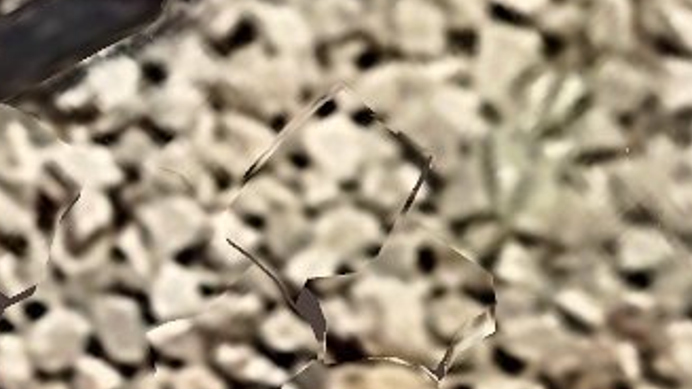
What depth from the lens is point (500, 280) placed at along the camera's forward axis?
113mm

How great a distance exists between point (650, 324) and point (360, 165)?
0.03 metres

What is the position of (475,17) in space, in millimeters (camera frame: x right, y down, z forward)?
(10, -13, 110)

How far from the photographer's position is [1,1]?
0.11 metres

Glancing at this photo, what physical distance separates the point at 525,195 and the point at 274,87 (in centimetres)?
2.1

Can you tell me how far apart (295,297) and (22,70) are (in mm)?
28

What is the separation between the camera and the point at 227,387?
4.45 inches

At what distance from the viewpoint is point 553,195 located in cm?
11.1

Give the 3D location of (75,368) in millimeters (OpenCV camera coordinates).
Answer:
(-21, 14, 111)

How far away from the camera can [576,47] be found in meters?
0.11

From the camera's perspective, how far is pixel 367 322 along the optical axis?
113 mm

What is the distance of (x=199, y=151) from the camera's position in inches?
4.33

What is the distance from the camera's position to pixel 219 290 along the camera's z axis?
111mm

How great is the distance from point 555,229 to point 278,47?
0.03 metres

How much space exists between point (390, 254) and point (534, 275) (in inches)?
0.43

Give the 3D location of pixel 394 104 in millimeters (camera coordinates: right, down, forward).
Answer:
(4, -7, 109)

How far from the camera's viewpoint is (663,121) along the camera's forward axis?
0.11 metres
